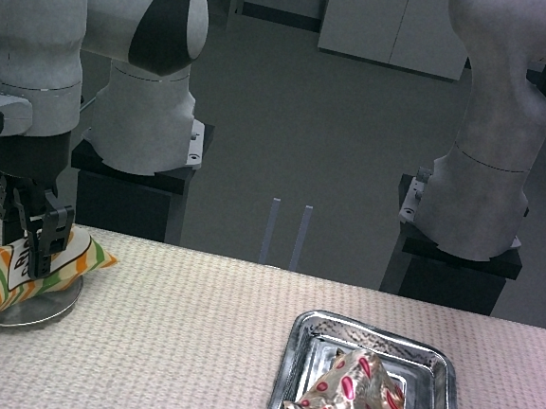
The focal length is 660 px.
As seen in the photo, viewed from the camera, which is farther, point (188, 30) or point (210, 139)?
point (210, 139)

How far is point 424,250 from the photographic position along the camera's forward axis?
3.153ft

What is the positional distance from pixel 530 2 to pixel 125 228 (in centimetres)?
63.4

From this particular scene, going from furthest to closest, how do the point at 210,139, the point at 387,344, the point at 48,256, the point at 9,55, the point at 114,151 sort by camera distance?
1. the point at 210,139
2. the point at 114,151
3. the point at 387,344
4. the point at 48,256
5. the point at 9,55

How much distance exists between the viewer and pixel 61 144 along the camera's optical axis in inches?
24.81

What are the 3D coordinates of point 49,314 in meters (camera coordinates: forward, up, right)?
(0.704, -0.117, -0.237)

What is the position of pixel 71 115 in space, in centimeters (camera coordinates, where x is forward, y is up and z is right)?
(61.7, 8.3, -18.7)

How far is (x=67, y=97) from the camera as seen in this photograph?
1.973 ft

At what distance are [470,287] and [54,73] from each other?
0.661 meters

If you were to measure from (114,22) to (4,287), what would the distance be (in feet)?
0.933

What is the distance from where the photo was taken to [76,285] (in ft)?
2.443

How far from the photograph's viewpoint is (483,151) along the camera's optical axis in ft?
2.904

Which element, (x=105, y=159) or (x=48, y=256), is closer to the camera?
(x=48, y=256)

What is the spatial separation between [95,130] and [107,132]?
0.115 ft

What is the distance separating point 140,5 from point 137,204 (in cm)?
42.1

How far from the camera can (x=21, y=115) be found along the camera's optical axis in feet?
1.910

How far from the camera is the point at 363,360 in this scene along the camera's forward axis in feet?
2.213

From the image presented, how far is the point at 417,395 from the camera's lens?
71.8 cm

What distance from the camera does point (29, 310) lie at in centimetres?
70.7

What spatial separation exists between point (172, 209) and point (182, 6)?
442mm

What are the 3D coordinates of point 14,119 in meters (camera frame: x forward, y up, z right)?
(0.582, 0.074, -0.226)

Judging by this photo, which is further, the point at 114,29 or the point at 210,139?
the point at 210,139

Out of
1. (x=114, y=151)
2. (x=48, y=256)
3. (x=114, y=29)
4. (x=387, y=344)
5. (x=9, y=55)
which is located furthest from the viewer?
(x=114, y=151)
